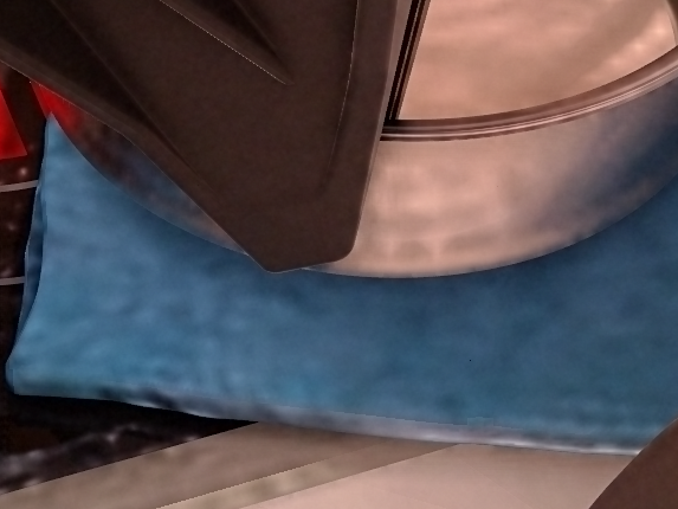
Input: What depth does the camera see the spot at pixel 286,350 at?
Output: about 0.468 m
Input: distance the spot at pixel 265,432 and the spot at pixel 272,128
Output: about 0.048 m
Input: What depth does the camera see the spot at pixel 239,210 at?
Output: about 0.448 m
